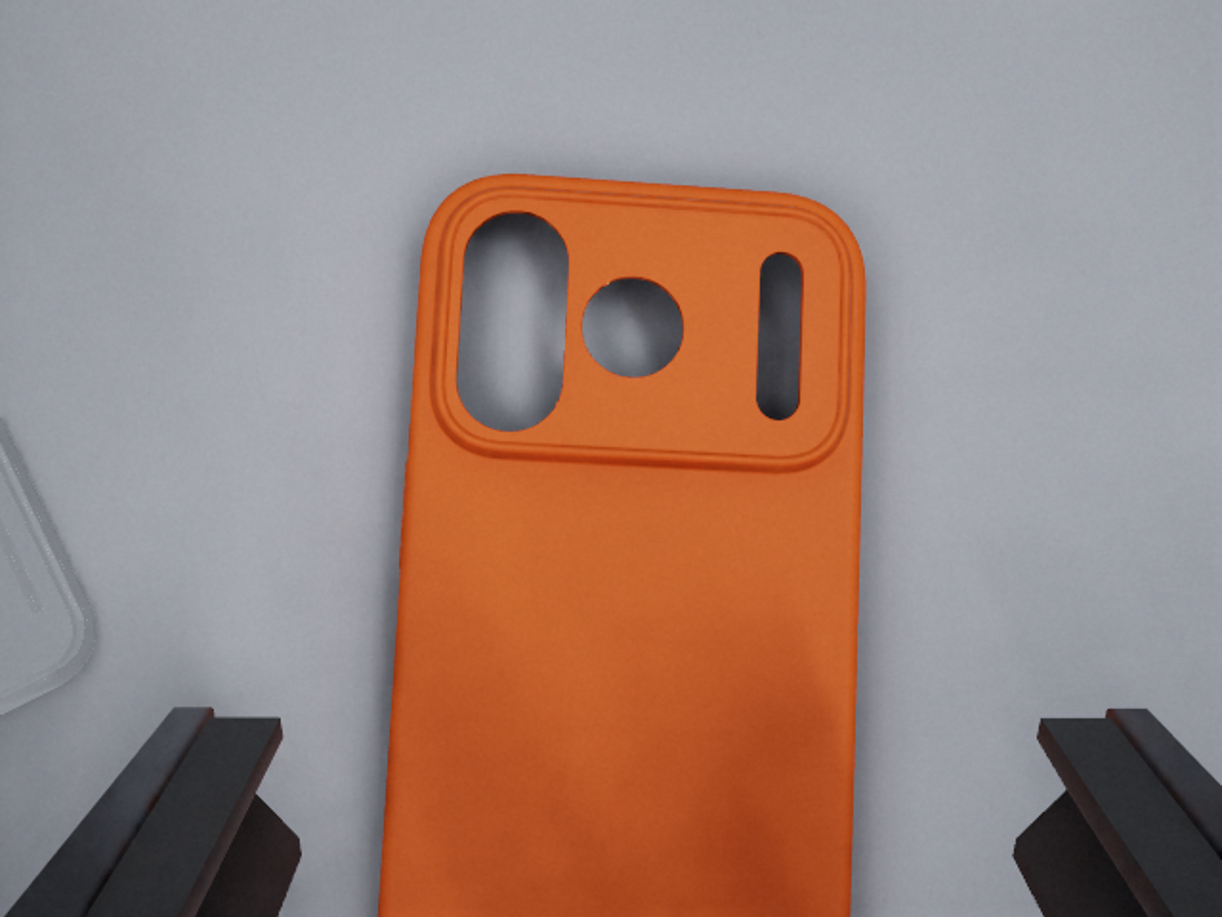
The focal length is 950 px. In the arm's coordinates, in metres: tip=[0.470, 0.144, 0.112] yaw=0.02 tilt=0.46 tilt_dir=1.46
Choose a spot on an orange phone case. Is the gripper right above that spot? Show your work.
Orange phone case: pixel (652, 553)
Spot straight below the gripper: (630, 664)
Gap right in the picture ≈ 0.003 m
Gap up in the picture ≈ 0.018 m
Picture right, in the arm's axes = (cos(yaw), sin(yaw)) = (cos(0.02), sin(0.02)) = (1.000, 0.020)
Picture up, in the arm's axes = (-sin(yaw), cos(yaw)) = (-0.020, 1.000)
Move = gap right × picture right + gap up × picture up = 0.003 × (1.000, 0.020) + 0.018 × (-0.020, 1.000) = (0.003, 0.018) m
Target = tip + move = (0.470, 0.144) + (0.003, 0.018) = (0.473, 0.162) m
Length of the move = √(0.003² + 0.018²) = 0.018 m
Lined up (within 0.02 m)? 0.018 < 0.02, so yes
